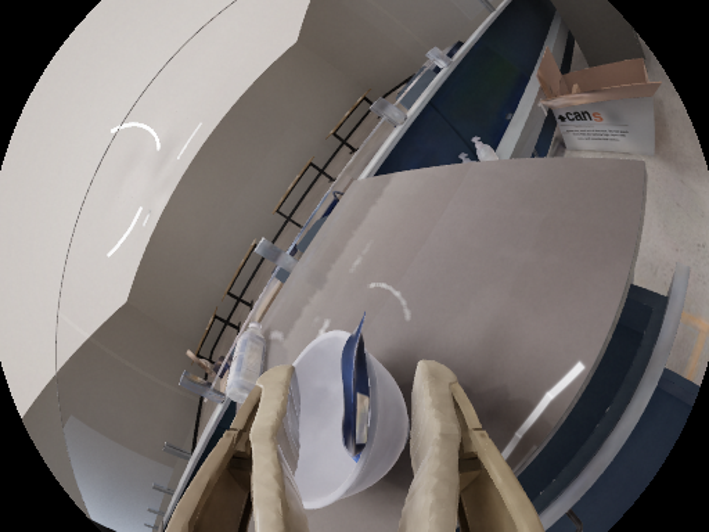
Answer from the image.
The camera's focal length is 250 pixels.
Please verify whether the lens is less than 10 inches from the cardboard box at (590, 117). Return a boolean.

False

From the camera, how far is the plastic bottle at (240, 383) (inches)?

15.7

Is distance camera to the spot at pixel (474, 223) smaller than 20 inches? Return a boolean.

True

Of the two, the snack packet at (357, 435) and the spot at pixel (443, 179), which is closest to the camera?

snack packet at (357, 435)

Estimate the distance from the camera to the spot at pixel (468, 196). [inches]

9.8

